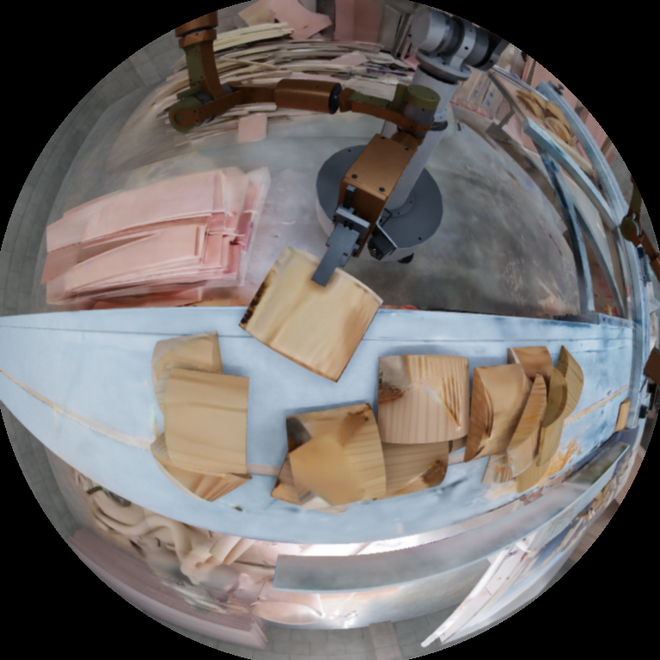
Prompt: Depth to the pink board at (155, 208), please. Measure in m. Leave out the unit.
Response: 0.784

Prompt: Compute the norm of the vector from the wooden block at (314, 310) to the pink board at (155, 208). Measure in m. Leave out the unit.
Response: 1.132

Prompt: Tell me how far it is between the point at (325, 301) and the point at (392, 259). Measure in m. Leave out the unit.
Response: 0.778

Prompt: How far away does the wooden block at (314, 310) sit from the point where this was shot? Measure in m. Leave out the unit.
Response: 0.233

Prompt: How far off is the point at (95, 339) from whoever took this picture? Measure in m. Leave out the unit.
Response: 0.254

